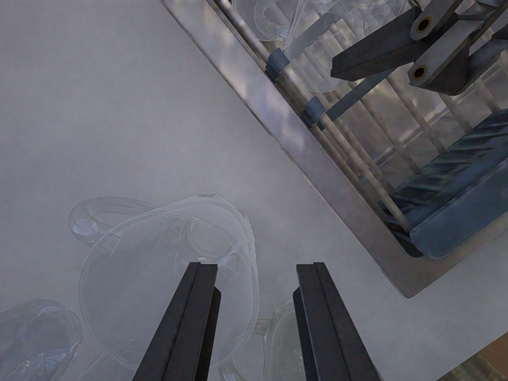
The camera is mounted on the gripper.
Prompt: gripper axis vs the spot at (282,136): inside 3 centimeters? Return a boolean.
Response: false

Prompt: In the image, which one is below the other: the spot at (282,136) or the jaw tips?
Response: the jaw tips

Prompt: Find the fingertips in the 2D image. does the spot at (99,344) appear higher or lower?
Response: lower

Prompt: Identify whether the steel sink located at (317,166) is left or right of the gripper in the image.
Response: right

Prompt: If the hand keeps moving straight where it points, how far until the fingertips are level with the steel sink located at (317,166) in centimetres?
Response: 8.9 centimeters

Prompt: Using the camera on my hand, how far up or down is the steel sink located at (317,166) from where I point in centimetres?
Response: up 2.1 centimeters

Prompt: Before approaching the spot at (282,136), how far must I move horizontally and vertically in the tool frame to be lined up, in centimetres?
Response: right 2.0 centimeters, up 4.3 centimeters

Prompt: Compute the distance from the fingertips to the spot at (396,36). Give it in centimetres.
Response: 14.0 centimeters

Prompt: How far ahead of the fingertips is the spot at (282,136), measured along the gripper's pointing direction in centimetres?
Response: 9.7 centimeters

